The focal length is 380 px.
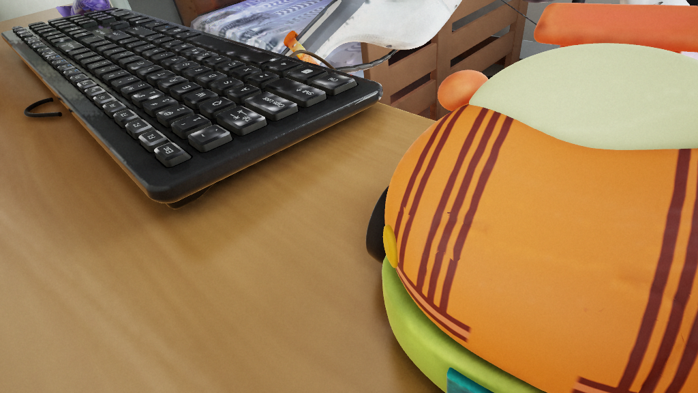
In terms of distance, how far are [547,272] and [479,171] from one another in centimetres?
2.2

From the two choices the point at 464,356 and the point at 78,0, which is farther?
the point at 78,0

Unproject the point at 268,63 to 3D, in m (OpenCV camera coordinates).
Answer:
(-0.053, -0.087, 0.250)

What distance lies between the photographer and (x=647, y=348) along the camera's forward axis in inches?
2.23

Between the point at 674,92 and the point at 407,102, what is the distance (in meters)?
2.04

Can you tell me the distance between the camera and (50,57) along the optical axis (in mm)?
300

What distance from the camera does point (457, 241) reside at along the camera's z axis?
0.07 meters

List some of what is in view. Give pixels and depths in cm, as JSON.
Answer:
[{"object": "black keyboard", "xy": [138, 82], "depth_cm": 24.0}]

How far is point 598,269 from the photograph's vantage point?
2.38 inches

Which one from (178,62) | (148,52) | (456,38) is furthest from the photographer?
(456,38)

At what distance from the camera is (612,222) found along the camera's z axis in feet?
0.20

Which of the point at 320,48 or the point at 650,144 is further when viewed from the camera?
the point at 320,48

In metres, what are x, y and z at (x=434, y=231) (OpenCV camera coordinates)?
(0.017, 0.007, 0.075)

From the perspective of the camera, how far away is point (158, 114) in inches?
7.61

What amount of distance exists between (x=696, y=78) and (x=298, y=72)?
190 millimetres

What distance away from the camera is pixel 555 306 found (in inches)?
2.44

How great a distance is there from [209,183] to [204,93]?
7.6 cm
